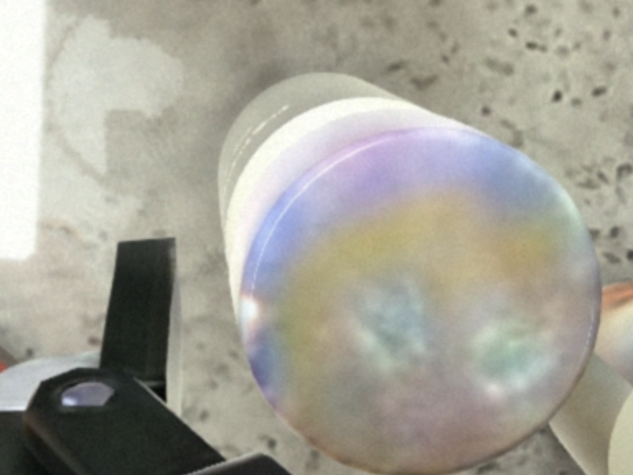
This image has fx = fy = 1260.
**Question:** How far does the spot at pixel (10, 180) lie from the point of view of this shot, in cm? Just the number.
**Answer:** 28.1

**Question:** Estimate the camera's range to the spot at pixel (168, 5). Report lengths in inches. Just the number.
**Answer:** 10.9

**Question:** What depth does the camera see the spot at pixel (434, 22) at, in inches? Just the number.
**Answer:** 11.1

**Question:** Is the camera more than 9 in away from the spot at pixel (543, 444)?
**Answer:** yes

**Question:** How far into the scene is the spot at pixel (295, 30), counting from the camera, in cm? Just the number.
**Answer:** 28.1

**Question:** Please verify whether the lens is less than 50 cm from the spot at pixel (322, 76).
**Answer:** yes

